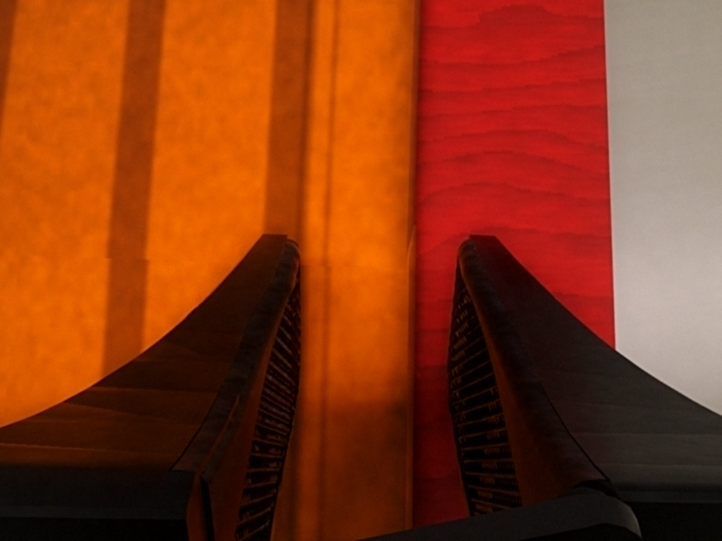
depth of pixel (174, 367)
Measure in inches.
~3.4 inches
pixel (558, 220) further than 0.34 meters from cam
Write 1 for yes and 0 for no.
0
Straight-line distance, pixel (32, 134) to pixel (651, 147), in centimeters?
~17.9 centimeters
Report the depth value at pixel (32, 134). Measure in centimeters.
~14.6 centimeters
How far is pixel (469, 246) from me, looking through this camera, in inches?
~4.7 inches
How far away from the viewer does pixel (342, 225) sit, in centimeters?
~14.3 centimeters
